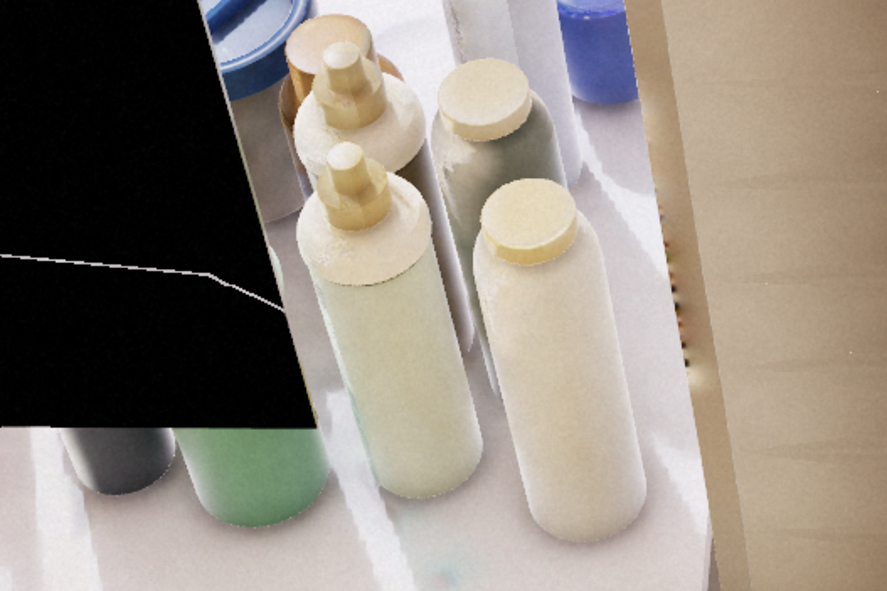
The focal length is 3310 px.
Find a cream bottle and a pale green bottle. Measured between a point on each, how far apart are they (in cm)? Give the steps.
Cream bottle: pixel (559, 302), depth ≈ 119.1 cm
Pale green bottle: pixel (369, 327), depth ≈ 123.7 cm
Gap in the image plane ≈ 7.6 cm
Depth gap = 123.7 - 119.1 = 4.6 cm
Total distance = √(gap in the image plane² + depth gap²) = √(7.6² + 4.6²) = 8.9 cm
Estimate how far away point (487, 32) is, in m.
1.333
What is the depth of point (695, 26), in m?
1.046
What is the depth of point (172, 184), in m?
1.049
